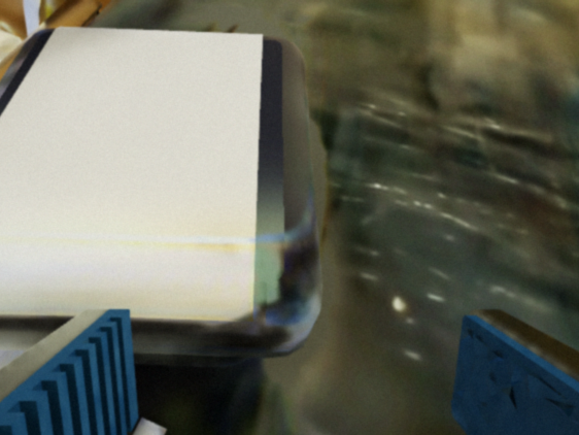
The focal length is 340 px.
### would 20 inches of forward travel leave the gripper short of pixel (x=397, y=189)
no

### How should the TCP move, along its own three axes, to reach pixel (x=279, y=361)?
0.1 inches right; 2.7 inches down; 4.8 inches forward

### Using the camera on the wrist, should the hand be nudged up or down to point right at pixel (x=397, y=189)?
up

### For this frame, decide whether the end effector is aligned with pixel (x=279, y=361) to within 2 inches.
no

